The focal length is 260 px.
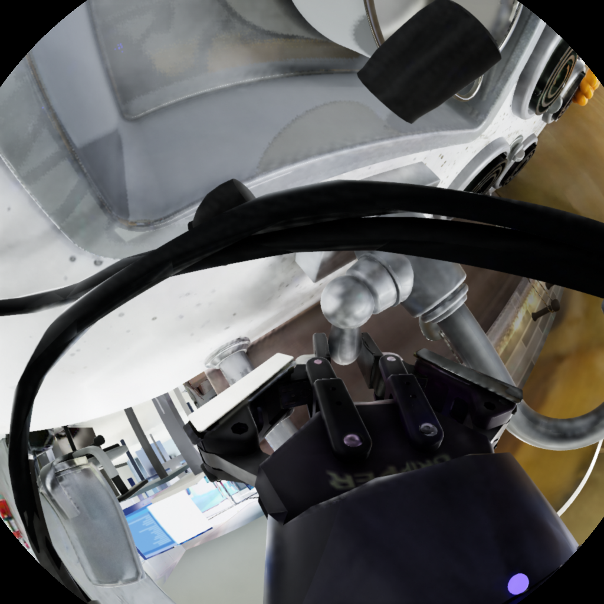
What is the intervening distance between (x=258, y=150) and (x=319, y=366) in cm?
9.6

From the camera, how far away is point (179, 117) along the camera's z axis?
0.080 m

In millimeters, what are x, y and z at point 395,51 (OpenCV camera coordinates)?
(13, -34, 21)

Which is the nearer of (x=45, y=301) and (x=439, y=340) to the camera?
(x=45, y=301)

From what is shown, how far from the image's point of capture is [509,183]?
0.362 meters

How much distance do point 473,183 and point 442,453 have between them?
240 millimetres

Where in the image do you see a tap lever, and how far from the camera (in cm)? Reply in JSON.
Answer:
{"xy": [347, 314], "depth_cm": 10.7}

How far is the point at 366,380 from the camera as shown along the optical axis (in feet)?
0.471

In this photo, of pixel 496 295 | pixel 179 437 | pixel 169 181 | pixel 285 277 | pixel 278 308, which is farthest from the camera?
pixel 179 437

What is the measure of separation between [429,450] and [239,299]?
12.2 cm

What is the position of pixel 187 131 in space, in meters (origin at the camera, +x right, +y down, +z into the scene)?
(-0.045, -0.067, 0.078)

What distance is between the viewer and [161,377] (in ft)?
0.555

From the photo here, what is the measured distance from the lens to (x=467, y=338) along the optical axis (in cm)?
11.0

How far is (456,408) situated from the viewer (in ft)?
0.330

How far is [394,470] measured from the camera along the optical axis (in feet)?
0.199

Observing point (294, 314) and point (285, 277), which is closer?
point (285, 277)

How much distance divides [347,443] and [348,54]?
193 mm

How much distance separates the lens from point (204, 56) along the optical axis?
0.069 m
